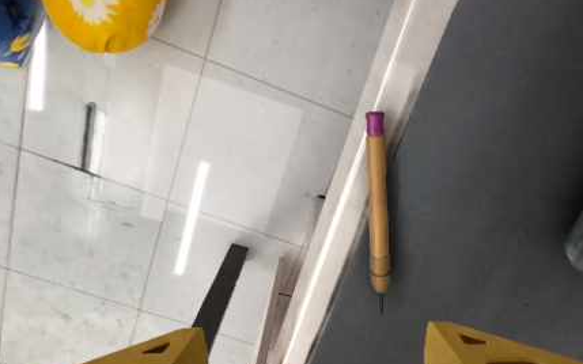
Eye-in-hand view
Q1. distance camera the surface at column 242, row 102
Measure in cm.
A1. 75.7 cm.

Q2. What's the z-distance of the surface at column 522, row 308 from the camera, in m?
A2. That's 0.171 m.

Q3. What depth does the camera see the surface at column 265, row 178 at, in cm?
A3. 80.8 cm from the camera.

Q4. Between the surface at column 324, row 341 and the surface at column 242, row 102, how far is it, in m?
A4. ~0.629 m

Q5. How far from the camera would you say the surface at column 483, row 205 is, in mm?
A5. Its depth is about 155 mm.

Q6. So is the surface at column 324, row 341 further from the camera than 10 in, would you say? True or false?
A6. false

